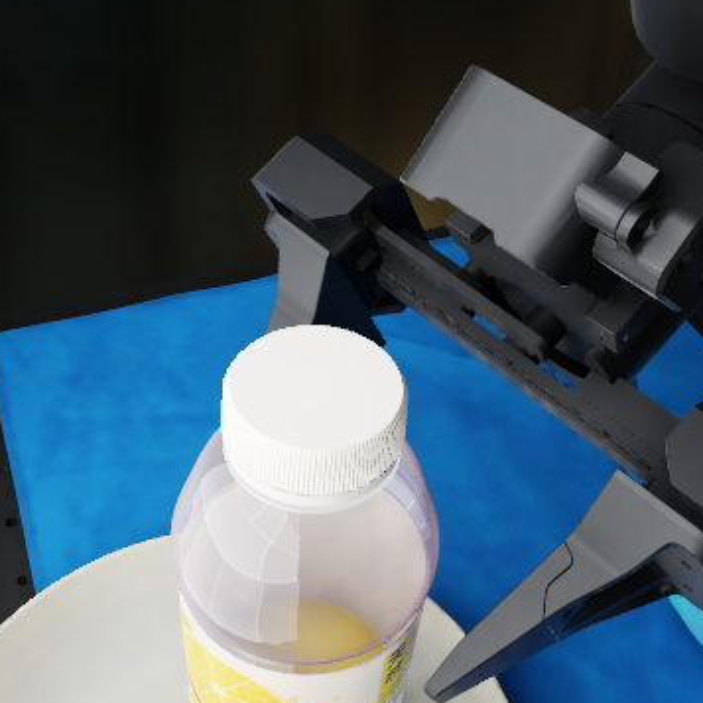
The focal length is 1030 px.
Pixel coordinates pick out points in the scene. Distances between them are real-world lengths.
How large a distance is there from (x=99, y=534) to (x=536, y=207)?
278mm

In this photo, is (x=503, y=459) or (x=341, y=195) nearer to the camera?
(x=341, y=195)

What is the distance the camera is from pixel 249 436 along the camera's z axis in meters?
0.213

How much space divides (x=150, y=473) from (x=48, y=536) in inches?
2.00

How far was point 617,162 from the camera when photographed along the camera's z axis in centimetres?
21.5

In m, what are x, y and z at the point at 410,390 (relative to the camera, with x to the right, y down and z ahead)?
(0.029, 0.019, 0.499)

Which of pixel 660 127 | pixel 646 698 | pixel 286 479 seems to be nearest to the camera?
pixel 286 479

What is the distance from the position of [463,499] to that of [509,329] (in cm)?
18.9

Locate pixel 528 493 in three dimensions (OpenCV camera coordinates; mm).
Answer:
(79, 63, 459)

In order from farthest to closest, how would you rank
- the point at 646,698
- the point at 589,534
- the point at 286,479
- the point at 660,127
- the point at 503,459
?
the point at 503,459, the point at 646,698, the point at 660,127, the point at 589,534, the point at 286,479

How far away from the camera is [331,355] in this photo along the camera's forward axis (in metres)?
0.230

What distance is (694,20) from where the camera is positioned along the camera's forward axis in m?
0.240

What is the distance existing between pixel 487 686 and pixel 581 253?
19.9 centimetres

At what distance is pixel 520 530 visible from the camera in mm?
444

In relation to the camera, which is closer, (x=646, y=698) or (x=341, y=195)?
(x=341, y=195)

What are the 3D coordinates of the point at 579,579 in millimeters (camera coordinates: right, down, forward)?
(55, 55, 247)

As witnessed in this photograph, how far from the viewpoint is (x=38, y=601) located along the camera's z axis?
0.377 m

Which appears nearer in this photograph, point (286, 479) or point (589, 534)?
point (286, 479)

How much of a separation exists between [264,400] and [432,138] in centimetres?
7.1

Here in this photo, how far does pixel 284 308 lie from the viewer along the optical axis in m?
0.304

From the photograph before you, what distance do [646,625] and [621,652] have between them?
0.018m

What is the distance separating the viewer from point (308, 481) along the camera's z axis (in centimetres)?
21.4

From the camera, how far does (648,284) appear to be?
217 mm
